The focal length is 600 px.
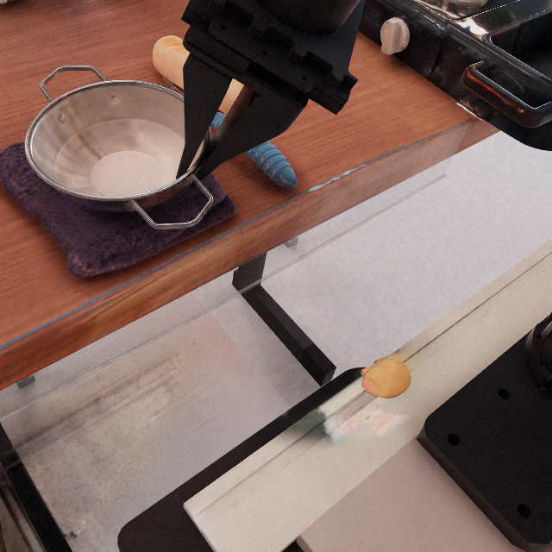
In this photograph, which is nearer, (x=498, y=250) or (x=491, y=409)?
(x=491, y=409)

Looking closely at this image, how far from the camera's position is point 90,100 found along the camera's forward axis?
355mm

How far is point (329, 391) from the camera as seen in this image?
0.307 metres

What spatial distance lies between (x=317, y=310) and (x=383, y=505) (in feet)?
3.213

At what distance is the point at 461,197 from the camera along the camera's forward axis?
5.035ft

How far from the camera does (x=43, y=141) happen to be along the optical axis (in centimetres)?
33.5

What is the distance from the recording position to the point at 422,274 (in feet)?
4.416

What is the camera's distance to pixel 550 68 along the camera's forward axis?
513 mm

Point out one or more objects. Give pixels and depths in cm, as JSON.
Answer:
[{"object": "silver metal pot", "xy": [115, 153], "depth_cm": 36.1}]

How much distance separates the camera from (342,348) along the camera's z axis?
1.190m

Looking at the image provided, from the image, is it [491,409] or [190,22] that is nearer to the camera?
[190,22]

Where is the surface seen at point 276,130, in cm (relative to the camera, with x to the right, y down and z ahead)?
(0.0, -6.9, 28.5)

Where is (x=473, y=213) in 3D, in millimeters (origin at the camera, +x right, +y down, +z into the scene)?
(490, -155, 1503)

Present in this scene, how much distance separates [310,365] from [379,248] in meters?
0.383

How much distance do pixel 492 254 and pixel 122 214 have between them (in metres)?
1.237

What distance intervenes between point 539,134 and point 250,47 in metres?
0.283

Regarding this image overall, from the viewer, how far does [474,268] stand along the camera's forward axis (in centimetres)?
138.2

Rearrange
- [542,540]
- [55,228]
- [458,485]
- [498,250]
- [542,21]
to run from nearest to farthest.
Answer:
[542,540] < [458,485] < [55,228] < [542,21] < [498,250]
